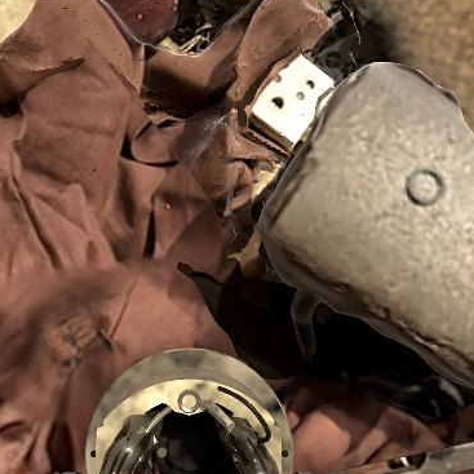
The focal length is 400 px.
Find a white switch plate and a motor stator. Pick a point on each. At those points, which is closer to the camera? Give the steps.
White switch plate: pixel (301, 82), depth ~ 27.8 cm
Motor stator: pixel (249, 437), depth ~ 15.8 cm
Compare the depths: 15.8 < 27.8
Closer to the camera: motor stator
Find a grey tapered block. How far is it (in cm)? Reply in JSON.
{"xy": [406, 261], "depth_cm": 14.8}
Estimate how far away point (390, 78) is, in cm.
15.5
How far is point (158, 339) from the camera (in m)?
0.231
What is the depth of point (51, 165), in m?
0.240
